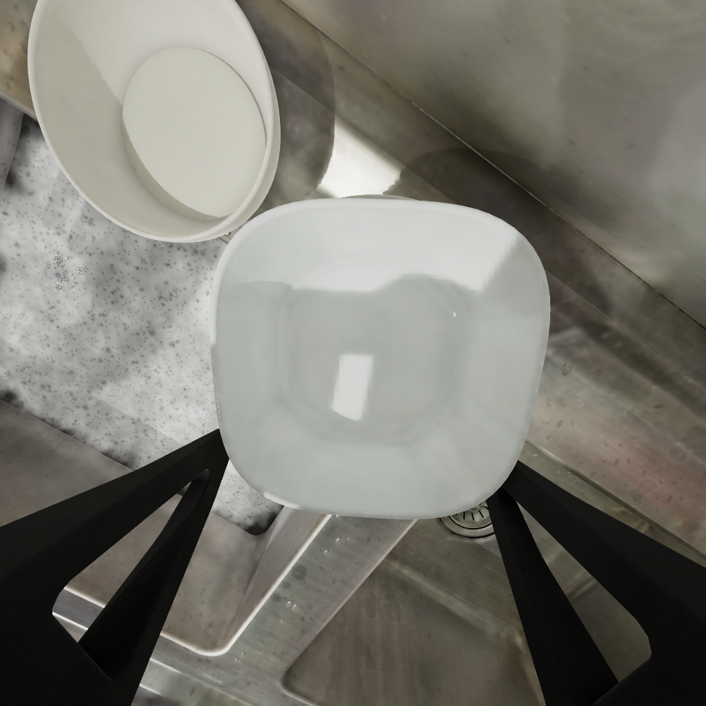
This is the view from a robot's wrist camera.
1. Along the gripper's forward direction, how far do the fingertips have left to the white bowl at pixel <118, 131>? In cm, please. Answer in a sentence.
The along-axis distance from the fingertips to the white bowl at pixel <118, 131> works out to 7.4 centimeters.
2. In this image, is the spot at <636, 485> less than 10 centimeters from the tips of the fingers? (yes/no)
No.
3. How far should I advance the hand so its fingertips are level with the spot at <383, 300>? In cm, please. Answer in a sentence.
The along-axis distance from the fingertips to the spot at <383, 300> works out to 1.2 centimeters.
4. How far should you strafe to line up with the white bowl at pixel <118, 131>? In cm, please. Answer in a sentence.
Lining my fingers up with the white bowl at pixel <118, 131> takes a sideways move of 11.2 centimeters to the left.
